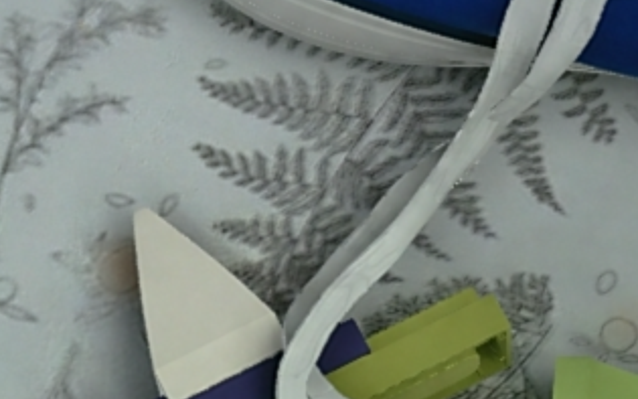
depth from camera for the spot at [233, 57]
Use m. The depth of the spot at [233, 57] is 1.003 m.
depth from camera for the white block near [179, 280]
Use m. The depth of the white block near [179, 280] is 0.957 m.
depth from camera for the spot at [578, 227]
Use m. The depth of the spot at [578, 227] is 0.984 m.
